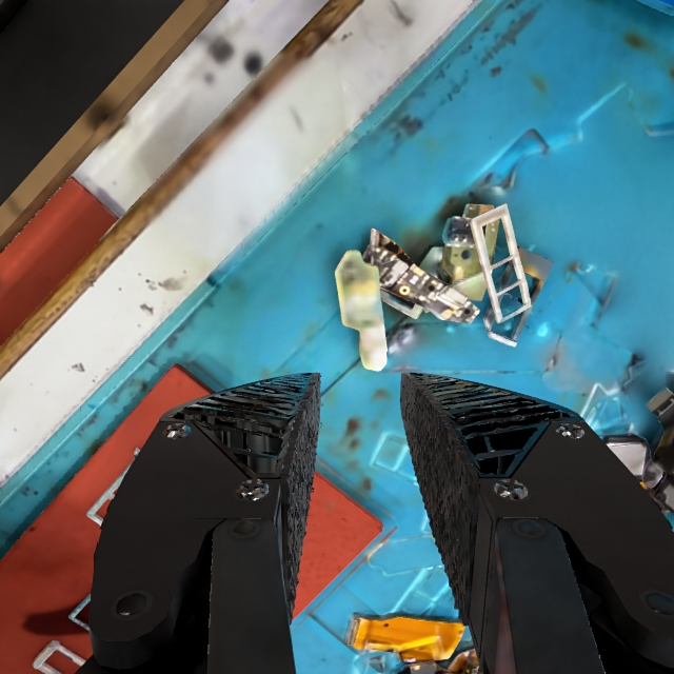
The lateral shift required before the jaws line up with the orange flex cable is 0.7 cm right.
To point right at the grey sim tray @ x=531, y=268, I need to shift 6.2 cm right and 2.4 cm up.
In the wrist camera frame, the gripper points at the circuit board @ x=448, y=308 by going up.
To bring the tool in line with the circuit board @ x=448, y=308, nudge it right.
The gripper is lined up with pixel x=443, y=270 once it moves 3.0 cm right and 2.4 cm up.
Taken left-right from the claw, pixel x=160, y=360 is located 7.0 cm left.
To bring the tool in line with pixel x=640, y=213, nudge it right.
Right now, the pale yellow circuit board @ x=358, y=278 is 5.1 cm from the gripper tips.
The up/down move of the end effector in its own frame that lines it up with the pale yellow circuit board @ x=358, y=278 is 2.2 cm up.
